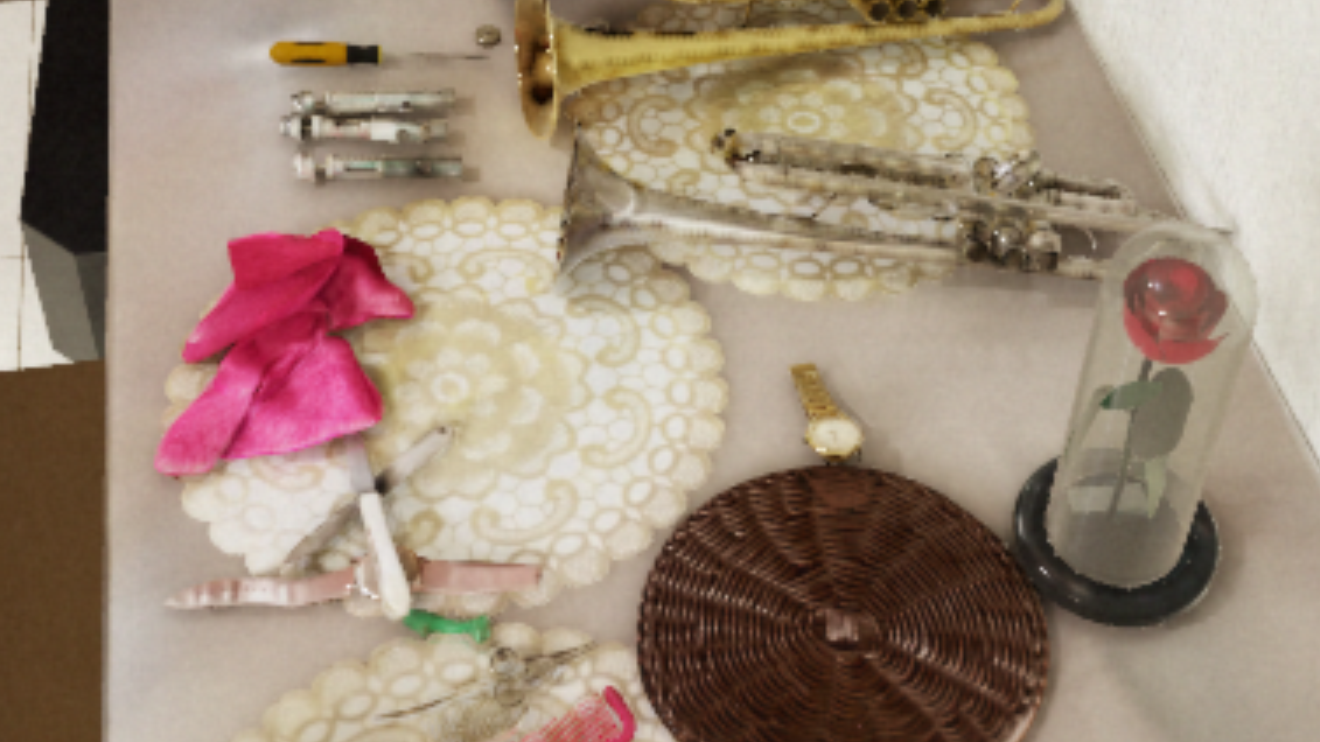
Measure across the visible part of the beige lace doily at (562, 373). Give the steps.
Physical span ≈ 24.9 cm
Endpoints: (361, 435), (710, 328)
Span in the image = sqrt((710 - 361)^2 + (435 - 328)^2) = 365 px
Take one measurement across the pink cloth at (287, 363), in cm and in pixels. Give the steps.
Physical span ≈ 13.6 cm
Endpoints: (190, 332), (380, 393)
Span in the image = sqrt((380 - 190)^2 + (393 - 332)^2) = 200 px
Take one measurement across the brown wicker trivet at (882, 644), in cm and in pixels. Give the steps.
Physical span ≈ 25.2 cm
Endpoints: (638, 644), (1050, 644)
Span in the image = 1050 - 638 = 412 px
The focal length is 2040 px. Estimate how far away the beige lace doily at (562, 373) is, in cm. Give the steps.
Depth = focal length * physical span / span in the image = 2040 * 24.9 / 365 = 139.2 cm
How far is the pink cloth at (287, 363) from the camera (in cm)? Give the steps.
Depth = focal length * physical span / span in the image = 2040 * 13.6 / 200 = 138.7 cm
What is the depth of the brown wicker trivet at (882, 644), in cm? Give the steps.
Depth = focal length * physical span / span in the image = 2040 * 25.2 / 412 = 124.8 cm
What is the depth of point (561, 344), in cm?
140.3
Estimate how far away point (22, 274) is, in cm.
243.5
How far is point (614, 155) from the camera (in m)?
1.546
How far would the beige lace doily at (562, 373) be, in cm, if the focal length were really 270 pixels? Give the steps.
Depth = focal length * physical span / span in the image = 270 * 24.9 / 365 = 18.4 cm
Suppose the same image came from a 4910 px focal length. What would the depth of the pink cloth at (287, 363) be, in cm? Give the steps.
Depth = focal length * physical span / span in the image = 4910 * 13.6 / 200 = 333.9 cm
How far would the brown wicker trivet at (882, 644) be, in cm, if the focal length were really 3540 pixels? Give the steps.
Depth = focal length * physical span / span in the image = 3540 * 25.2 / 412 = 216.5 cm
